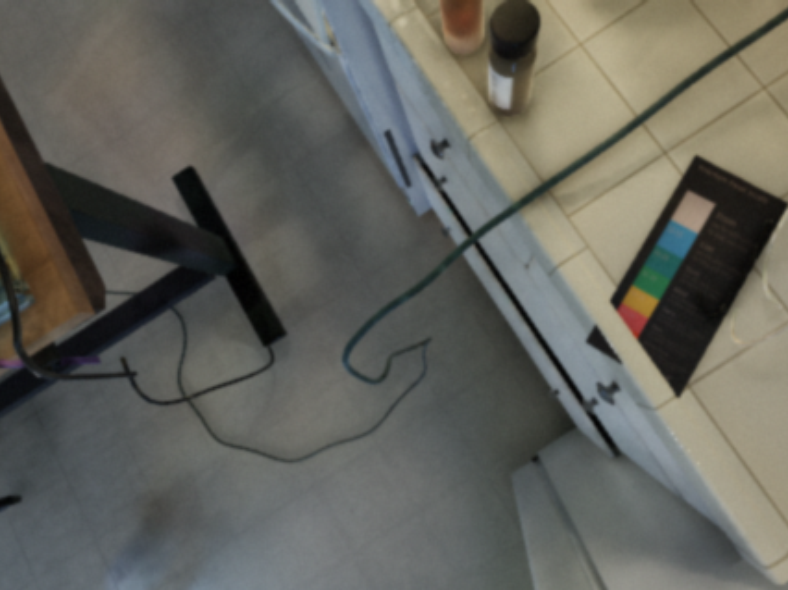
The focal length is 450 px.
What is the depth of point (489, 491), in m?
1.296
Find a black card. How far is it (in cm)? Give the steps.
Pixel: (707, 209)
Edges: (643, 350), (741, 177)
Apparent span = sqrt((741 - 643)**2 + (350 - 177)**2) = 199 px
Physical span ~ 19.0 cm
Distance from the camera = focal length * physical span / apparent span = 450 * 19.0 / 199 = 43.0 cm
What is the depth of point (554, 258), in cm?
43.4
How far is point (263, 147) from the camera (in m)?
1.491
